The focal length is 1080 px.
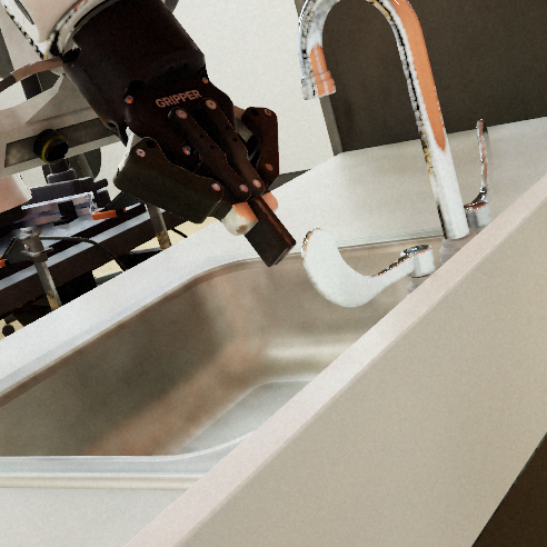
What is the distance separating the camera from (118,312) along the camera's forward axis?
102.1cm

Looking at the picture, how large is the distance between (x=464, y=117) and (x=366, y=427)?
1174mm

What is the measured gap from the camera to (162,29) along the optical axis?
0.648m

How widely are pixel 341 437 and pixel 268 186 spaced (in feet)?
1.012

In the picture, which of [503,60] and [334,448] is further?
[503,60]

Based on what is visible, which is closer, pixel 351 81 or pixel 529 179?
pixel 529 179

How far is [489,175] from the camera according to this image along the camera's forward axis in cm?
83.4

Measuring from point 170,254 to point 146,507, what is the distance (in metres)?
0.672

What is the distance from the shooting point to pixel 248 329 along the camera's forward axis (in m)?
1.110

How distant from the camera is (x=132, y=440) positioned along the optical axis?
0.969 m

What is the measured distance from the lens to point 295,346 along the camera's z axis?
3.574ft

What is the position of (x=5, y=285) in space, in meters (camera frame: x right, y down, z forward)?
(-0.288, 0.013, 1.183)

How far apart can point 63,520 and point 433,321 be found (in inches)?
10.45

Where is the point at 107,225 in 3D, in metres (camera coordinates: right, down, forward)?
(-0.206, -0.060, 1.362)

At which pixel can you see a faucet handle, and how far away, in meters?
[478,208], 0.764 meters

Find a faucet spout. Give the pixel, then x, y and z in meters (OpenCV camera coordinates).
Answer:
[408, 35], at (0.086, -0.152, 0.692)

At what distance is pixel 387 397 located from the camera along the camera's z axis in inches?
16.24

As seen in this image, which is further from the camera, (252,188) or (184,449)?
(184,449)

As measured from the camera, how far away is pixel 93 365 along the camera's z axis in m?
0.956
